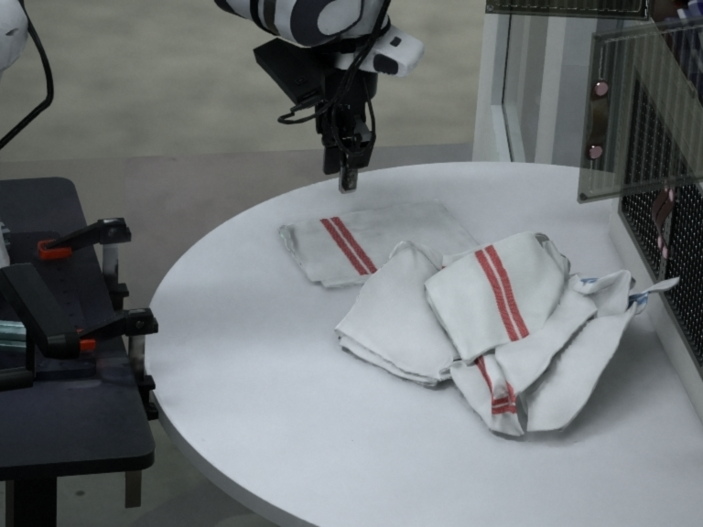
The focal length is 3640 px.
Would you say pixel (320, 31) or pixel (120, 204) is farther from the camera?

pixel (120, 204)

Depth ordering question: pixel (172, 439) in front of pixel (13, 162) relative to the camera? (Y/N)

Y

Estimate the distance between the camera and pixel (109, 403). Report lengths in meters. Just the number.

3.98

Where along the depth axis is pixel (12, 231), counting from the camera, in meters? Just the number.

4.29

what depth is the blue striped towel at (606, 296) at
Report lengths in meters. Just the number.

4.20

How far is pixel (537, 303) from where the picture was taken, in meters? Just the number.

4.20

